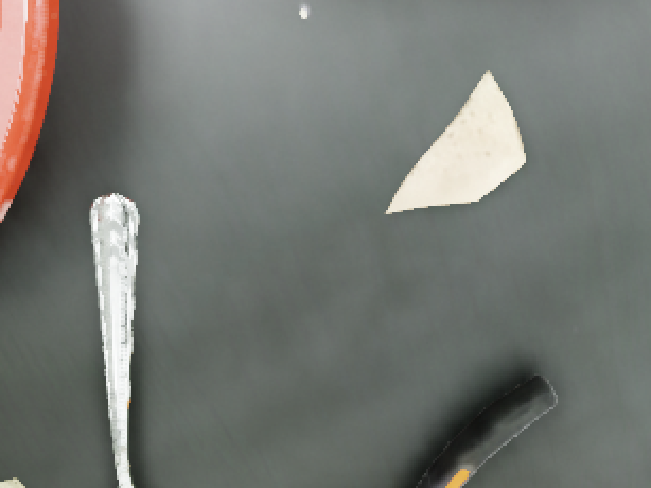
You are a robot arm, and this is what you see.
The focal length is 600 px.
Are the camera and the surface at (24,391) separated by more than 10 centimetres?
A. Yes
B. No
A.
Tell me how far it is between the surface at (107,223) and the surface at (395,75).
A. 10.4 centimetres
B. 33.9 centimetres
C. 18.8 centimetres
A.
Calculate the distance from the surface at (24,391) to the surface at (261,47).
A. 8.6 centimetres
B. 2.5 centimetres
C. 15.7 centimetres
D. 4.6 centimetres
C.
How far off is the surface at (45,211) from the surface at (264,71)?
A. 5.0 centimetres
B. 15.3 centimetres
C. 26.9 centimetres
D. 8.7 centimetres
D.
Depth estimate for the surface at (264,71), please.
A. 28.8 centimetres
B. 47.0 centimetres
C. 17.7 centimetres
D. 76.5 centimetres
C.
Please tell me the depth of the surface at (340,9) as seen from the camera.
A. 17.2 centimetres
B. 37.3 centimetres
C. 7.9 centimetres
A.
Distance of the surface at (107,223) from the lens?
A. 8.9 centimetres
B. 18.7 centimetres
B.
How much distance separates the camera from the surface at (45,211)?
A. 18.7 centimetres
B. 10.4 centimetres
A.
